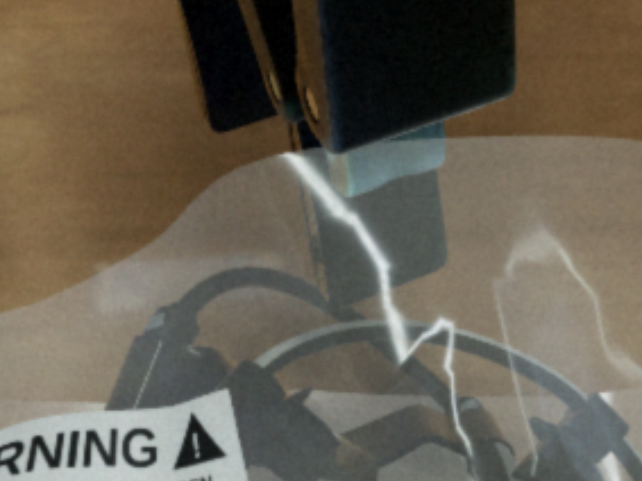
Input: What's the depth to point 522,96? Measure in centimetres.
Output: 36.9
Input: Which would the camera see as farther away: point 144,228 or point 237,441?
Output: point 144,228
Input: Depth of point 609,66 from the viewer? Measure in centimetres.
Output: 37.8
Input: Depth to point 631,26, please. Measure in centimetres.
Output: 38.8
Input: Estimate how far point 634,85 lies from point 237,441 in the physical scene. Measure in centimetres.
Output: 20.9
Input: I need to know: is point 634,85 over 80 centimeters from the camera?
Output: No.
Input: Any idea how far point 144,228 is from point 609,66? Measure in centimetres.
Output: 12.7
